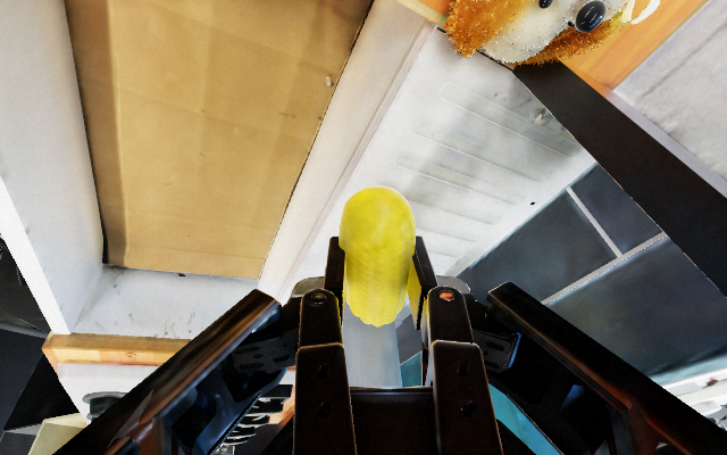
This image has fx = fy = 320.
The small plush dog at (528, 31) and the yellow corn at (383, 242) are 3.0 inches apart.
Of the pair the surface at (50, 224) and the yellow corn at (383, 242), the one farther out is the surface at (50, 224).
The range from the camera to the surface at (257, 295) is 3.7 inches.
Comparing the surface at (98, 271) and the surface at (632, 272), the smaller distance from the camera belongs to the surface at (632, 272).
Taking depth into account, the surface at (257, 295) and the surface at (685, 185) are 4.4 inches apart.
The 3D distance between the surface at (632, 272) and the surface at (98, 271) comes to 16.1 inches.
From the lens, the small plush dog at (528, 31) is about 3.5 inches away.
From the surface at (494, 50) to the surface at (278, 423) it is 26.3 inches.
